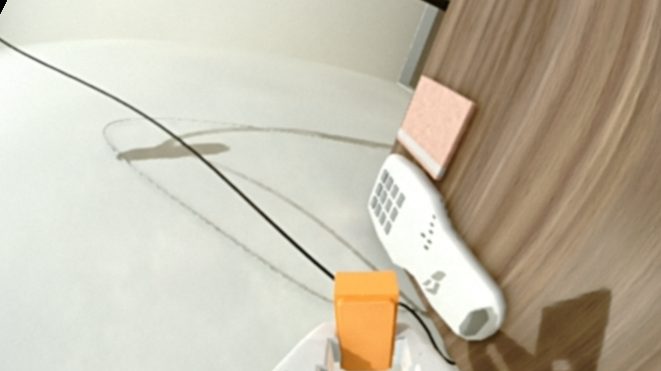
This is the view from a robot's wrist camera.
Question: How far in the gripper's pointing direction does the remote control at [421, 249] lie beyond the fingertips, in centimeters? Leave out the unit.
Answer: 14.0

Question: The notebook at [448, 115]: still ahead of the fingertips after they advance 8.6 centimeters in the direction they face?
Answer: Yes

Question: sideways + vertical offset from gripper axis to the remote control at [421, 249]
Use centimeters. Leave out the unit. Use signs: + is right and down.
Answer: [+5.9, +6.2]

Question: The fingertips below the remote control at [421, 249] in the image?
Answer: Yes

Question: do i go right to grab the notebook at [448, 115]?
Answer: Yes

